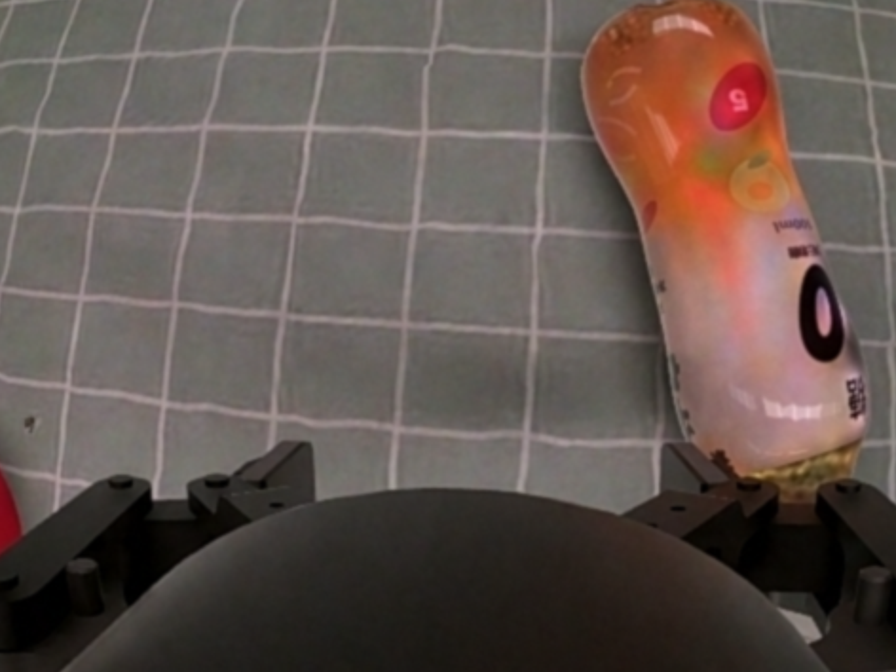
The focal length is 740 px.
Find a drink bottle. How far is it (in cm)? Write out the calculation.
Pixel: (667, 67)
Edge pixels: (651, 275), (816, 226)
Size in pixels = √((816 − 651)² + (275 − 226)²) = 172 px
True size ≈ 5.7 cm
Distance from the camera = focal length × true size ÷ size in pixels = 740 × 5.7 ÷ 172 = 24.5 cm
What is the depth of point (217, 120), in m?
0.30
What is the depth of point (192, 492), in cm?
12.3
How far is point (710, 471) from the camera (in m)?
0.14
